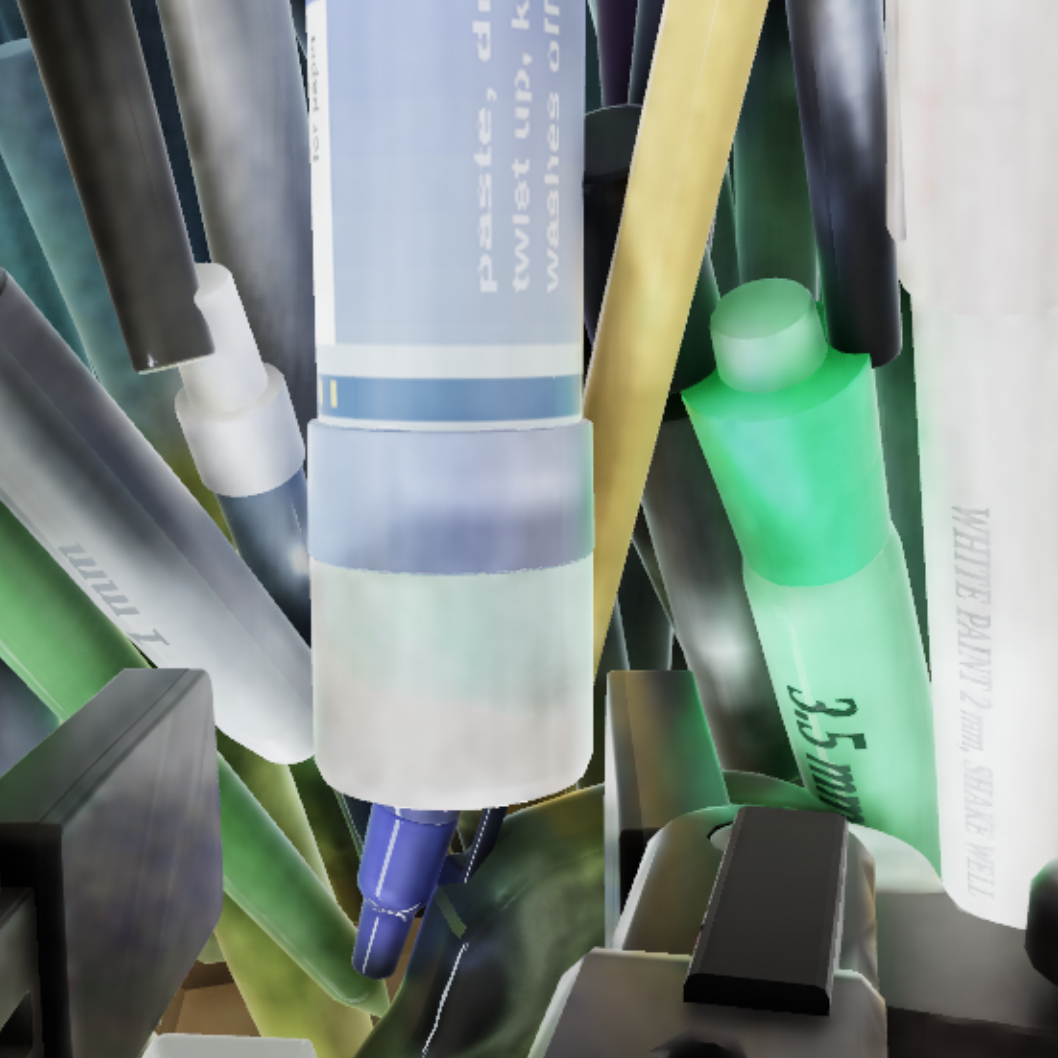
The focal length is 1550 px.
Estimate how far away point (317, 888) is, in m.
0.17
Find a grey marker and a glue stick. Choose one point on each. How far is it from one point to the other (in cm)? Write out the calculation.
Grey marker: at (123, 555), depth ≈ 13.0 cm
Glue stick: at (496, 196), depth ≈ 11.9 cm
Difference in the image plane ≈ 4.2 cm
Depth difference = 13.0 - 11.9 = 1.1 cm
Straight-line distance = sqrt(difference in the image plane^2 + depth difference^2) = sqrt(4.2^2 + 1.1^2) = 4.3 cm
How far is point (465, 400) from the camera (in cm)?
12.1
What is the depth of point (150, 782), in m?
0.11
